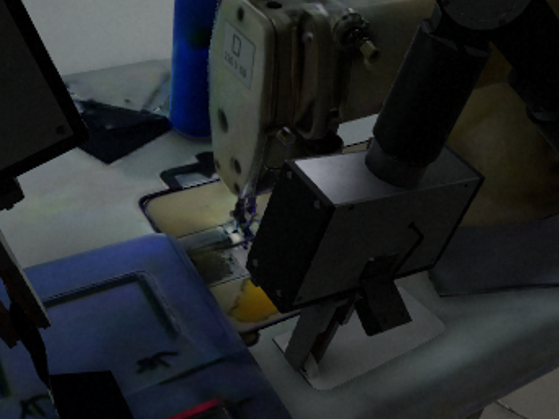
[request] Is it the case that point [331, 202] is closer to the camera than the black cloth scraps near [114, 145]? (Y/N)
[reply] Y.
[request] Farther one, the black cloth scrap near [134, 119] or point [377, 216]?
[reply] The black cloth scrap near [134, 119].
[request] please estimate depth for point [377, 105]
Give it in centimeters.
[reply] 55.6 cm.
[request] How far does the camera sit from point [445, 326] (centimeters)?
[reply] 59.8 cm.
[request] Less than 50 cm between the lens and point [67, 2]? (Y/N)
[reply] N.
